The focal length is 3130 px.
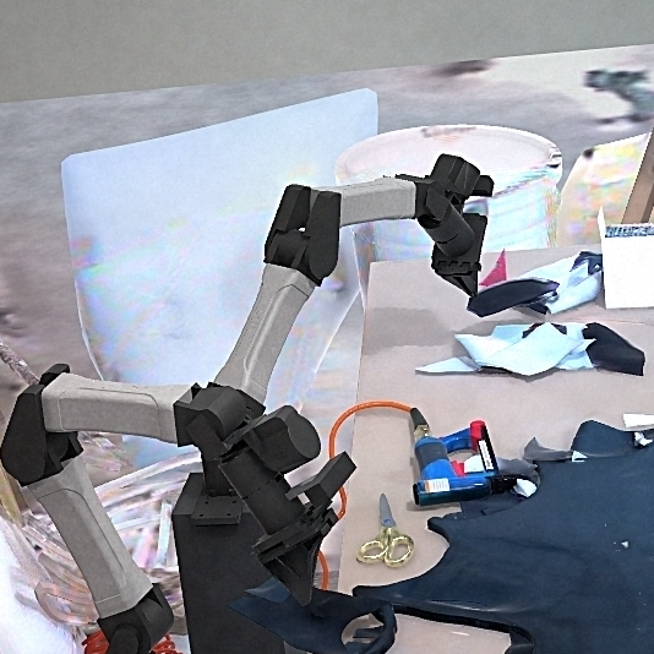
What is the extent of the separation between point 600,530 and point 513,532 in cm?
11.9

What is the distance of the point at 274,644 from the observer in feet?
14.85

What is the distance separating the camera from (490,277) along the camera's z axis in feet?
16.96

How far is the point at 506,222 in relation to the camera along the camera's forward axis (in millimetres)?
6094

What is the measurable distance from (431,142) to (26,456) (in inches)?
106.96

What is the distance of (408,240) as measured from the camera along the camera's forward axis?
611.1cm

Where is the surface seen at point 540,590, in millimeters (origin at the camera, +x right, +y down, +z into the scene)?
(280, 346, 4095)

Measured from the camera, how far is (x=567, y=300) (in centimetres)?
501.2

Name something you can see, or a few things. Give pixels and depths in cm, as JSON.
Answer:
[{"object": "dark scrap", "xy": [484, 303], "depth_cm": 487.4}, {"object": "pale blue scrap", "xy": [529, 360], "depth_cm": 479.5}]

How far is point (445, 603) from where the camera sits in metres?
4.12

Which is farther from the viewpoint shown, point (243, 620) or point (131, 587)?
point (243, 620)

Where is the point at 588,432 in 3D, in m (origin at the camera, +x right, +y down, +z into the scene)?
(0.380, 0.154, 4.540)

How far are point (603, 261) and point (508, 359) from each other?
0.27 meters

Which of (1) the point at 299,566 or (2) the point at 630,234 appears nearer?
(1) the point at 299,566

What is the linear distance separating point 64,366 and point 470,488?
30.05 inches

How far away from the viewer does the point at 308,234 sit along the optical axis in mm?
4505

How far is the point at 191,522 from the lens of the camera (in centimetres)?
446.9

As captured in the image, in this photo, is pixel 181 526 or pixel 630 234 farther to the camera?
pixel 630 234
